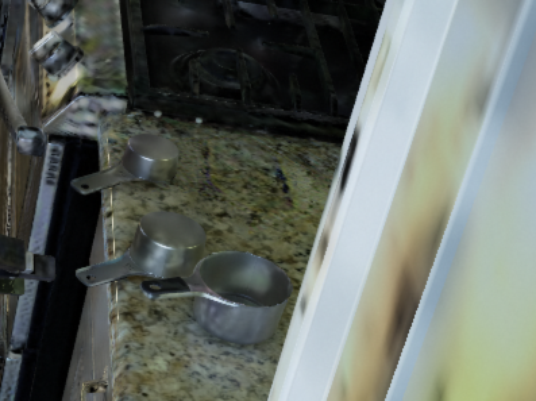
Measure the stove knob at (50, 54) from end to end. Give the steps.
Physical size ~ 4.0 cm
Edges: (40, 64), (66, 39)
Size in pixels = sqrt((66 - 40)**2 + (64 - 39)**2) = 36 px
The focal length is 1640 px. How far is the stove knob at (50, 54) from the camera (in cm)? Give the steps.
Distance from the camera = focal length * physical size / size in pixels = 1640 * 4.0 / 36 = 182.2 cm
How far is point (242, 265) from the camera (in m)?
1.510
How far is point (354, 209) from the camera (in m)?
0.847
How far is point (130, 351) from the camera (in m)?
1.424
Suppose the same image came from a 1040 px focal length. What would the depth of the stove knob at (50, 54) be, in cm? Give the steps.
Distance from the camera = focal length * physical size / size in pixels = 1040 * 4.0 / 36 = 115.6 cm
